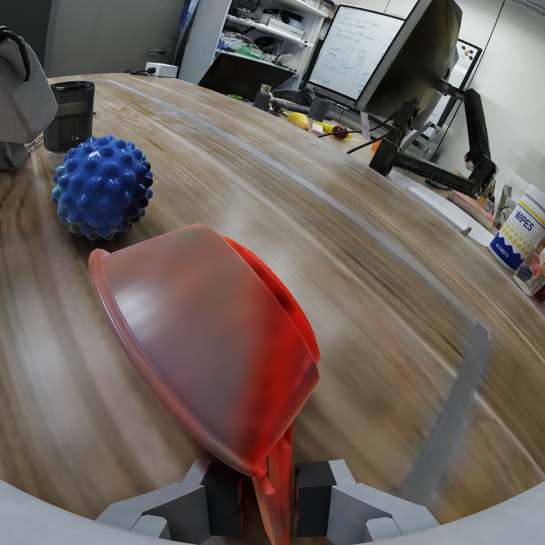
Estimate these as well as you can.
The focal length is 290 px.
Is the blue spiky ball near (97, 187) more remote from the camera than the red measuring cup near (250, 327)? Reply YES or NO. YES
Is the surface at (27, 73) more remote from the camera than the white wipes canister near (541, 214)? Reply YES or NO. NO
Is the surface at (354, 146) more remote from the camera than the surface at (485, 171)? Reply YES or NO. YES
Is the surface at (506, 285) more remote from the camera than the surface at (92, 196)? Reply YES or NO. YES
